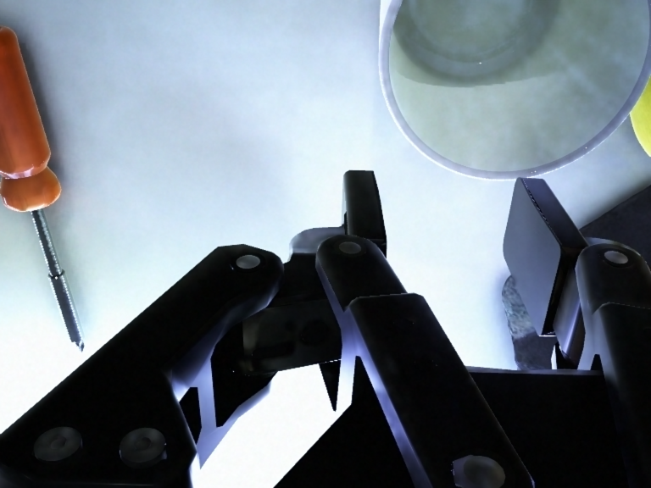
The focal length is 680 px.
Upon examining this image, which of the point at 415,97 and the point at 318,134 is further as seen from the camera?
the point at 318,134

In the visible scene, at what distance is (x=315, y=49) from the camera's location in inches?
12.80

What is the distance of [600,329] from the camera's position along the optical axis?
10.2 centimetres

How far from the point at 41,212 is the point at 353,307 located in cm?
29.8

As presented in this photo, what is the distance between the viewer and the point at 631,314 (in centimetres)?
10.1

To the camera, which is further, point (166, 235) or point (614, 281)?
point (166, 235)

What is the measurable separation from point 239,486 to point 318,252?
414 millimetres

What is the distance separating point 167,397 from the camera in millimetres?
87

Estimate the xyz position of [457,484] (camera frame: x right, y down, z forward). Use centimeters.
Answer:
(1.4, 2.5, 7.2)

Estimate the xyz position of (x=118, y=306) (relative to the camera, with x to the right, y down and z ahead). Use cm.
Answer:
(-12.4, 3.7, 40.8)

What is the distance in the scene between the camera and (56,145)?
1.159ft

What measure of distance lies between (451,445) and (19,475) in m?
0.048

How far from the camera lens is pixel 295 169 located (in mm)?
358

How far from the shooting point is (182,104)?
1.118 ft

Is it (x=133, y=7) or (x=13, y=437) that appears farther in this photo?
(x=133, y=7)

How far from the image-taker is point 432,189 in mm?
364

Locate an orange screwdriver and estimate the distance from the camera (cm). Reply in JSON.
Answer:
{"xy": [19, 125], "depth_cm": 32.0}
